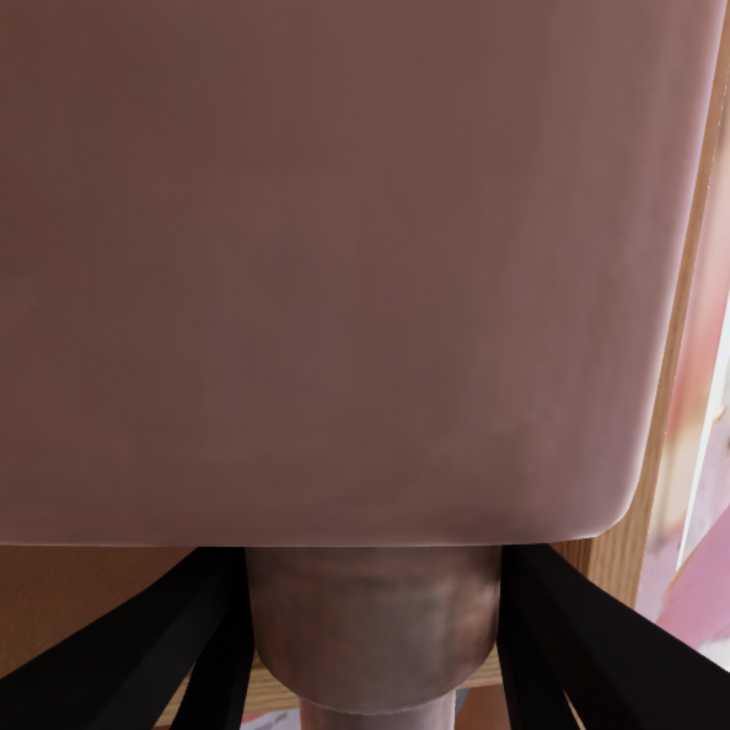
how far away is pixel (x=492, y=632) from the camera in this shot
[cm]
9.8 cm
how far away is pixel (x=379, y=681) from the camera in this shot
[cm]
8.8 cm
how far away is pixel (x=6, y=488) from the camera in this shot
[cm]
7.5 cm
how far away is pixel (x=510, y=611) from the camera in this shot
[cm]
10.0 cm
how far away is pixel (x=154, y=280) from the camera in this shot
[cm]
6.6 cm
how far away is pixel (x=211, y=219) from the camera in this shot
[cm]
6.4 cm
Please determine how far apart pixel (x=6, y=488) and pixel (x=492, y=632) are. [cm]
7.7 cm
